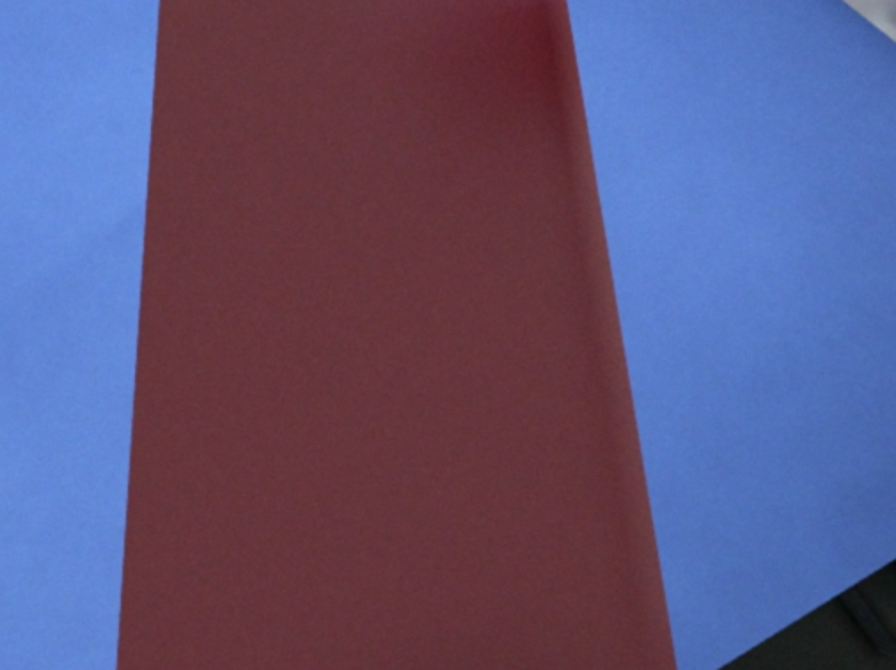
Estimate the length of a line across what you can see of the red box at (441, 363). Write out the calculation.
Physical size ≈ 9.0 cm
Endpoints: (136, 344), (629, 375)
Size in pixels = √((629 − 136)² + (375 − 344)²) = 494 px
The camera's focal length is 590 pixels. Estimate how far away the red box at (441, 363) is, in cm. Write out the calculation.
Depth = focal length × physical size ÷ size in pixels = 590 × 9.0 ÷ 494 = 10.7 cm
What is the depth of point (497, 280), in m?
0.100
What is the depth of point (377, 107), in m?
0.114
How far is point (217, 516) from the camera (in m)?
0.102
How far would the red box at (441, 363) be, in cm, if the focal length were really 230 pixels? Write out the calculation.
Depth = focal length × physical size ÷ size in pixels = 230 × 9.0 ÷ 494 = 4.2 cm
